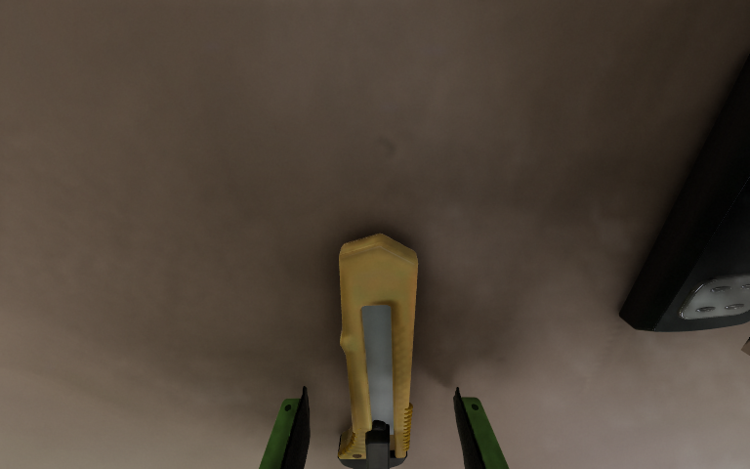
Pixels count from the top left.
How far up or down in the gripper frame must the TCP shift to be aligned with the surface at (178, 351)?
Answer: 21 millimeters up.
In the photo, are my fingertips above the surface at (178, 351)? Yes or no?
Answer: No.
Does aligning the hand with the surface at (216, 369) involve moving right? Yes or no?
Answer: No.
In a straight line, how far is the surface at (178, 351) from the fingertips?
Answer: 85 millimeters.
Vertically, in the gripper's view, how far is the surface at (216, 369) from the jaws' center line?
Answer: 8 millimeters up.
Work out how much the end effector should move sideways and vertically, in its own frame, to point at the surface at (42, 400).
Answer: 162 millimeters left; 15 millimeters down.
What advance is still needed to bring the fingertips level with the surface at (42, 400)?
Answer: 13 millimeters.
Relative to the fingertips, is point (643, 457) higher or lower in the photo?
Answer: Lower.
